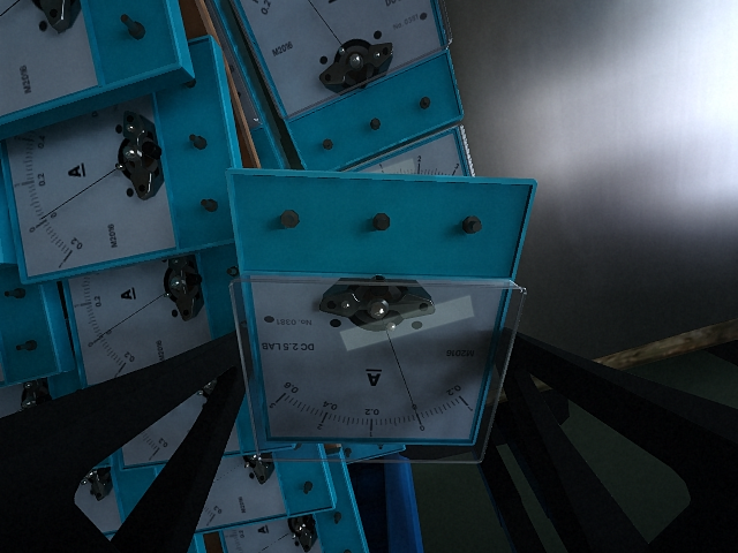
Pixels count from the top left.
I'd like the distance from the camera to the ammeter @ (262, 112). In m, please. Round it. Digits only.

0.15

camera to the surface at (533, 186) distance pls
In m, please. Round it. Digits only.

0.08

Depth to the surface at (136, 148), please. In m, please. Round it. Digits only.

0.12

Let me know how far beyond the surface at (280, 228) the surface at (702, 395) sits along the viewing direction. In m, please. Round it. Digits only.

1.07

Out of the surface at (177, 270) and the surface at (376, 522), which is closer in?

surface at (177, 270)

